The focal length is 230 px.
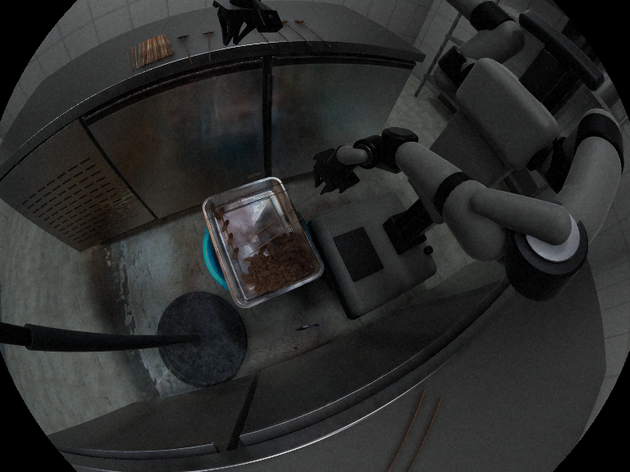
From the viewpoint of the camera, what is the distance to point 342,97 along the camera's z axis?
759 millimetres

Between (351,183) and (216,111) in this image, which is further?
(216,111)

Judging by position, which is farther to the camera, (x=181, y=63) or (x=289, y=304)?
(x=289, y=304)

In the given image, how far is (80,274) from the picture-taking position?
0.81 meters

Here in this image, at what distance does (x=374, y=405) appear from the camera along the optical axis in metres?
0.21

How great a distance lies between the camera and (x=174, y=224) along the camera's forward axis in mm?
1038

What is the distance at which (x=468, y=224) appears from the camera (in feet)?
0.63

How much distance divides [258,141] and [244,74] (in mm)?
306

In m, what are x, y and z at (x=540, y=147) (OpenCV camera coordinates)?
(0.367, -0.144, 0.227)

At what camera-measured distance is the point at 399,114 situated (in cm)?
172.3

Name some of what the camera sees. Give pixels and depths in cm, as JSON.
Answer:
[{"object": "steel tray", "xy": [281, 203], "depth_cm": 81.3}, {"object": "tall black stand", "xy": [196, 339], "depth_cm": 76.5}]

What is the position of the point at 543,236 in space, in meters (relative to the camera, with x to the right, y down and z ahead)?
(0.190, 0.000, 0.125)

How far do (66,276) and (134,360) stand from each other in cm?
70.6

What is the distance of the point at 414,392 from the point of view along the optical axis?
0.21 metres

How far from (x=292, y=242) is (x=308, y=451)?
24.81 inches

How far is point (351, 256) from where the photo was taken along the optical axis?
0.91 m

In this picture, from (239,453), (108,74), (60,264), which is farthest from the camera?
(60,264)

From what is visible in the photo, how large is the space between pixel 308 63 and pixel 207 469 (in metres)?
0.90
